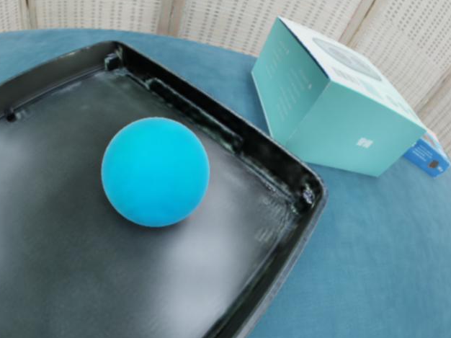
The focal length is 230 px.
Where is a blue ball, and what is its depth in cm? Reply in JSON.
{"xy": [163, 159], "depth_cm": 10.7}
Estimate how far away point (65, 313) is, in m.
0.100
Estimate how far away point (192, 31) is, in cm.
54.4
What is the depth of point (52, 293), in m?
0.103
